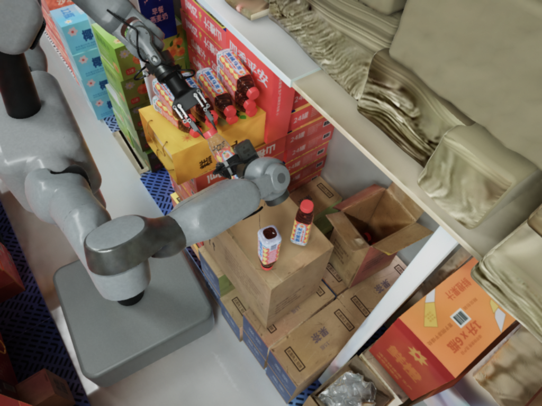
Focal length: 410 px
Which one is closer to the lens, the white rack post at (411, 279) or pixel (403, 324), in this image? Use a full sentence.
Looking at the white rack post at (411, 279) and pixel (403, 324), the camera sits closer to the white rack post at (411, 279).
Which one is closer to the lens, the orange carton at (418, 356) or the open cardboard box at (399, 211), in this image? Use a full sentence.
Looking at the orange carton at (418, 356) and the open cardboard box at (399, 211), the camera sits closer to the orange carton.
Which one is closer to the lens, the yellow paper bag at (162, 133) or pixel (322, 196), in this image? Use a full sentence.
Looking at the yellow paper bag at (162, 133) and pixel (322, 196), the camera sits closer to the yellow paper bag at (162, 133).
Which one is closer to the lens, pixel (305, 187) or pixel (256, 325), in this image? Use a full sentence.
Looking at pixel (305, 187) and pixel (256, 325), the camera sits closer to pixel (256, 325).
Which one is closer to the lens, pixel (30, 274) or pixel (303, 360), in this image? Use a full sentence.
Looking at pixel (30, 274) and pixel (303, 360), the camera sits closer to pixel (303, 360).
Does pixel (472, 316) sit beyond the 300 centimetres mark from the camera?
Nope
